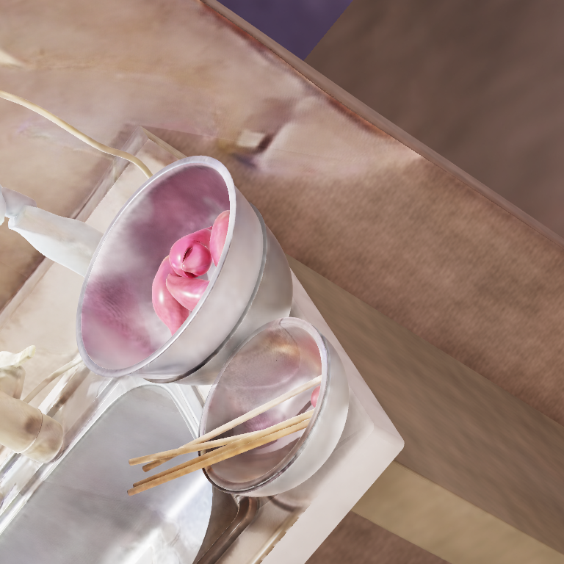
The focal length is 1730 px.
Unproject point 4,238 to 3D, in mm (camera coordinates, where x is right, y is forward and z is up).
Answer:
(-324, 2014, 51)

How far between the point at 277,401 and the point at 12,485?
0.501m

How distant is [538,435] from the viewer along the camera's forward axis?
226.9 cm

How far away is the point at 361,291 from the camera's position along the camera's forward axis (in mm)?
2232

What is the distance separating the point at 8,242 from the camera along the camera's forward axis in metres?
2.018

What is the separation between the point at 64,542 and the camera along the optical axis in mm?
2071

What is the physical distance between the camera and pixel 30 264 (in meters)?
2.039

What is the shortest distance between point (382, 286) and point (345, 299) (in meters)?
0.117

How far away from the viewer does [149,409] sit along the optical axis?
1999 millimetres

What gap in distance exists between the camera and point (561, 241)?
7.978 ft

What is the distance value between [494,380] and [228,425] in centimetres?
77.9

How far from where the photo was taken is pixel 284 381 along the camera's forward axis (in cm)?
173.0

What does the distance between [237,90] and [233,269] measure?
0.395 meters

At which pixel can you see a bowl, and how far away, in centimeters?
(321, 448), 160.3 centimeters

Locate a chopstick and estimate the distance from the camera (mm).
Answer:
[297,420], 1662 mm

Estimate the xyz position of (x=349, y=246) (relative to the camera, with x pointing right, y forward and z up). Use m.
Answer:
(0.086, 2.186, 0.045)

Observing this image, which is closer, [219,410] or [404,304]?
[219,410]

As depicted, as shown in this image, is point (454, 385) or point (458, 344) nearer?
point (454, 385)

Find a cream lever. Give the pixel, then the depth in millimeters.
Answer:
[9,361], 1995 millimeters
